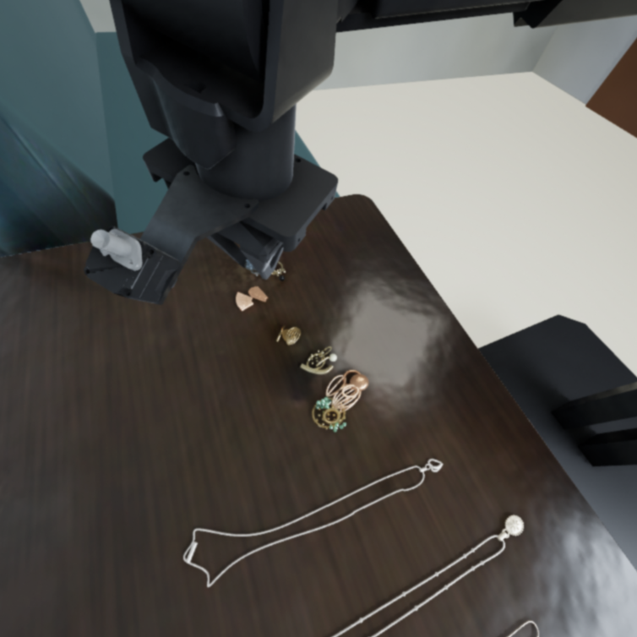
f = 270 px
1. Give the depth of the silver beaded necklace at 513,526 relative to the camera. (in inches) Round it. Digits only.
7
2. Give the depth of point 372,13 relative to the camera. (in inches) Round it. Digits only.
6
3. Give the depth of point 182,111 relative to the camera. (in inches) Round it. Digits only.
5
